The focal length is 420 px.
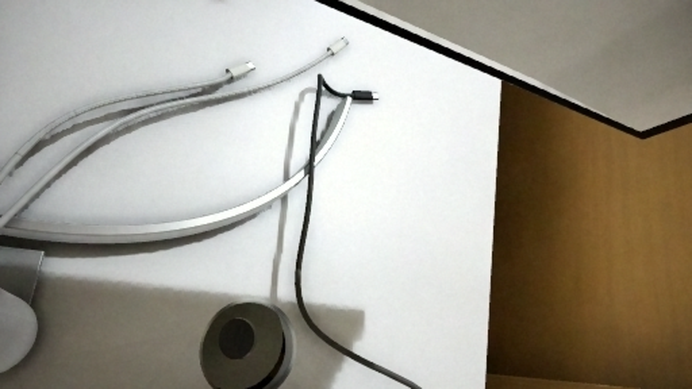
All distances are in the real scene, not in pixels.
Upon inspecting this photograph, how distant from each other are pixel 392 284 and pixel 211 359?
158 millimetres

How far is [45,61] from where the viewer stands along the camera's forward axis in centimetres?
29.1

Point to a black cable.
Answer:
(300, 253)

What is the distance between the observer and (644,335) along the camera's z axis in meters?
0.362

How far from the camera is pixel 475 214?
17.39 inches

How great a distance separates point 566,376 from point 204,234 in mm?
362

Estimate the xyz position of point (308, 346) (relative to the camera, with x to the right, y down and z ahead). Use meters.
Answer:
(-0.028, 0.114, 0.319)

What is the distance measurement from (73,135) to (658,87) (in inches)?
13.02

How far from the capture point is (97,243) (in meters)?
0.274

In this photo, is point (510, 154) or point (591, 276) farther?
point (510, 154)

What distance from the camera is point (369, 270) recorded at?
363mm

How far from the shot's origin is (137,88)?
1.033 feet

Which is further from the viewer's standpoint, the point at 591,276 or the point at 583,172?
the point at 583,172

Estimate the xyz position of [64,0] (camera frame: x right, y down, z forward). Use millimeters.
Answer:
(-205, -141, 308)

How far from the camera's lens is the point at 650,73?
157 mm

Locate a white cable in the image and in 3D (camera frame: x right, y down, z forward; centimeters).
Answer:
(339, 43), at (-0.6, -14.7, 41.4)

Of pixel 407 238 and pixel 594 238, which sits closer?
pixel 407 238

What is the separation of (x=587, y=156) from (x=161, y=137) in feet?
1.443

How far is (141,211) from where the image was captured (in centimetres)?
29.2
